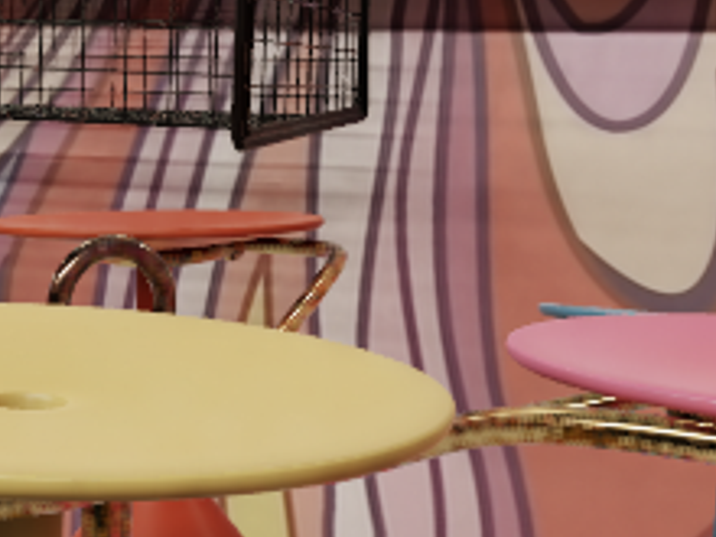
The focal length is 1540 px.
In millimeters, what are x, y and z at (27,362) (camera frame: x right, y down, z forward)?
(-32, 9, 149)

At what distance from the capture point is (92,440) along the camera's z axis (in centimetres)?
11.6

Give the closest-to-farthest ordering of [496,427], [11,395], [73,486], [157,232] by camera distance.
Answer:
[73,486], [11,395], [496,427], [157,232]

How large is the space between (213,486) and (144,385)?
0.04 m

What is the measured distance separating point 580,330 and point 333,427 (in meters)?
0.08

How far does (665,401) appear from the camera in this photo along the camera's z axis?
15.7cm

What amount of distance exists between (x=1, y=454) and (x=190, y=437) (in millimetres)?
17

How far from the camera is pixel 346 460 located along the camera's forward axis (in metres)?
0.11

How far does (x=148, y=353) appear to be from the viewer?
0.510 ft

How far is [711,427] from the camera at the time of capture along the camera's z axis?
156mm

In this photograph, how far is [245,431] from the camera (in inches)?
4.82

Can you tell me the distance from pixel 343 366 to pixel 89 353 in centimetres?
2.6

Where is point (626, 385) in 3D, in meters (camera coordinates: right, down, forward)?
(0.026, 0.011, 0.161)

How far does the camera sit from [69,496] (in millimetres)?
101

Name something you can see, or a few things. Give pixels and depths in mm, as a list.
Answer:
- black wire basket [239, 125]: 397 mm

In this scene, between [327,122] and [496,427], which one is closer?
[496,427]

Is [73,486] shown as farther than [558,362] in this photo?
No

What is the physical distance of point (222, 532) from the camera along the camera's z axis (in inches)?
13.33
